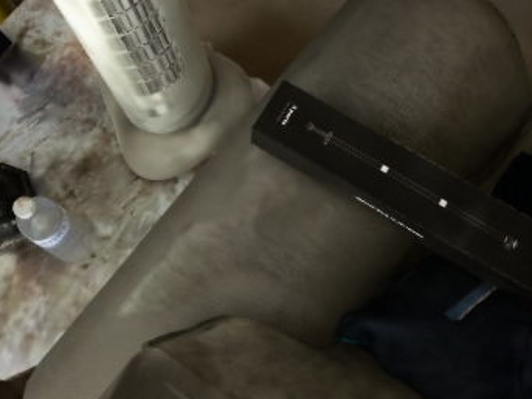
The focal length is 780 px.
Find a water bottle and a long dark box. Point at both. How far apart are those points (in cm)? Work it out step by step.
Water bottle: at (61, 236), depth ≈ 114.2 cm
Long dark box: at (481, 218), depth ≈ 100.4 cm
Offset in the image plane ≈ 57.9 cm
Depth offset = 114.2 − 100.4 = 13.8 cm
Distance = √(offset in the image plane² + depth offset²) = √(57.9² + 13.8²) = 59.5 cm
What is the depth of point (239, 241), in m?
1.060
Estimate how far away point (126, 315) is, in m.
1.048
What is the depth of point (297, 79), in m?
1.179
